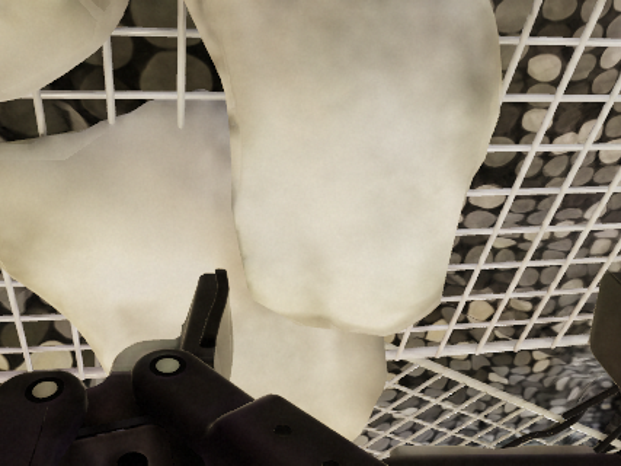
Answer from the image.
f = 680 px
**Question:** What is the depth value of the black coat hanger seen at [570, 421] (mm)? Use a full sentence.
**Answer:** Along the camera's viewing axis, the black coat hanger seen at [570, 421] is 572 mm out.

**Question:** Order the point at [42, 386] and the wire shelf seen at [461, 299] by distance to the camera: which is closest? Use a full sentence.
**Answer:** Weighing the point at [42, 386] against the wire shelf seen at [461, 299] for camera distance, the nearer is the point at [42, 386].

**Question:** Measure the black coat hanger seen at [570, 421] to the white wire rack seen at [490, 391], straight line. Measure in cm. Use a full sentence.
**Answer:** Measured in 3D, the distance from the black coat hanger seen at [570, 421] to the white wire rack seen at [490, 391] is 9.6 cm.

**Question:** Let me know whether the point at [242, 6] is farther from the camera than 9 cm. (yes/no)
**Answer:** yes

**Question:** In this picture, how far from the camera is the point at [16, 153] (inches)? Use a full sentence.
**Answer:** The camera sees the point at [16, 153] at a depth of 10.1 in.

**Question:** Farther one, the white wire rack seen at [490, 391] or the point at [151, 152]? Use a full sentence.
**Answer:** Checking the white wire rack seen at [490, 391] against the point at [151, 152], the farther from the camera turns out to be the white wire rack seen at [490, 391].

